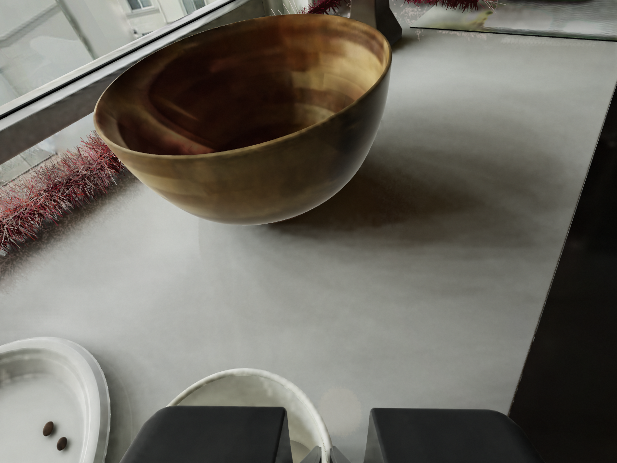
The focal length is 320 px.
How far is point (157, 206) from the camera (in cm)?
43.5
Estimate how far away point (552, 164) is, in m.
0.376
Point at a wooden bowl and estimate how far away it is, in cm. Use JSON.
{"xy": [314, 109], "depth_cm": 46.6}
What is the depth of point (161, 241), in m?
0.391
